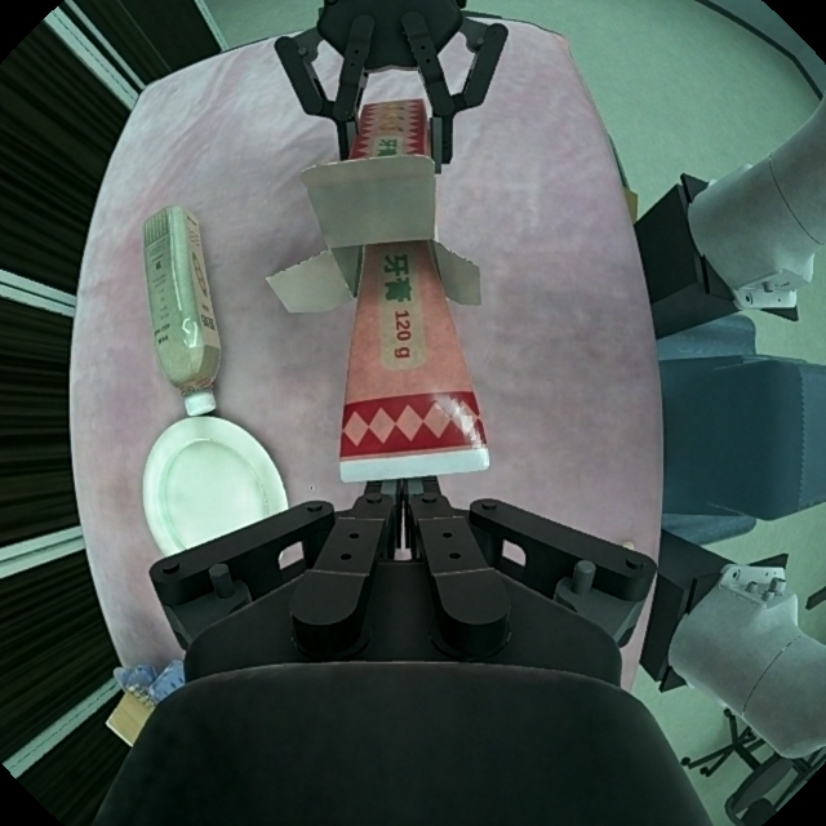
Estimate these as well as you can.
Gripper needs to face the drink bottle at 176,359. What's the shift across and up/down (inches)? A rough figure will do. 8 inches to the left; 2 inches up
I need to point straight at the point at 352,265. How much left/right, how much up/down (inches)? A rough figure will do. 1 inch to the left; 4 inches up
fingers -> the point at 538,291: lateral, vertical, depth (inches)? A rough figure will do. 5 inches to the right; 4 inches up; 8 inches forward
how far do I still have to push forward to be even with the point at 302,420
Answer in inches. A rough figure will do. 7 inches
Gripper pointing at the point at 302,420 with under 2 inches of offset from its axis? no
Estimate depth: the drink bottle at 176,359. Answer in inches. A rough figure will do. 11 inches
